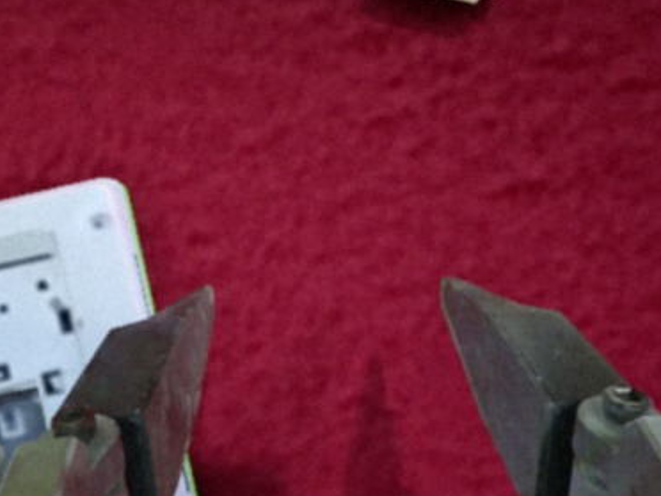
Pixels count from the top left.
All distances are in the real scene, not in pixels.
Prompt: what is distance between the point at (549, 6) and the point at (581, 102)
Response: ~3.2 cm

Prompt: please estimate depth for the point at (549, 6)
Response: ~19.5 cm

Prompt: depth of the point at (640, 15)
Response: ~19.7 cm

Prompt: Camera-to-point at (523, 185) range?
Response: ~19.3 cm

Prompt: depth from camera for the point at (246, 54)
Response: ~18.9 cm

